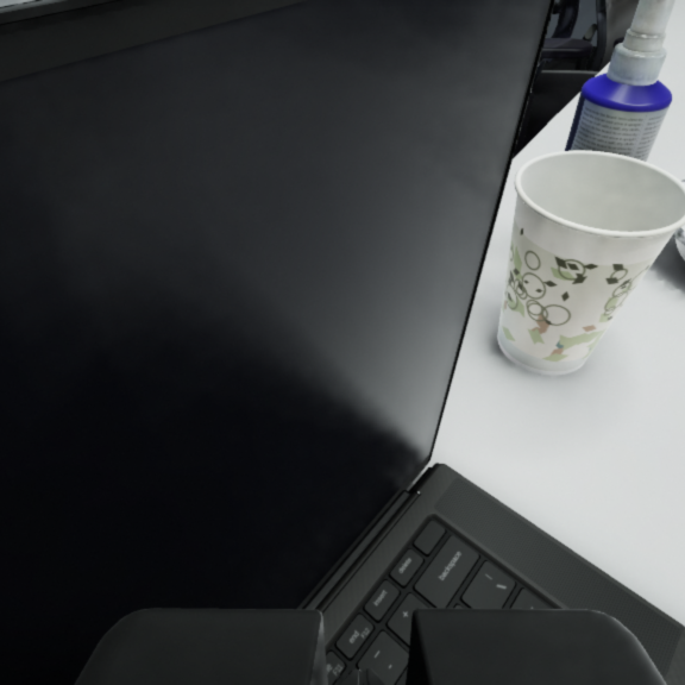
**Quick check: width of the patterned paper cup? (in meters) A rough figure will do. Tell me briefly.**
My estimate is 0.08m.

**How far is the patterned paper cup from where the picture was taken? (in meters) A rough figure will do. Tell me briefly.**
I'd estimate 0.31m.

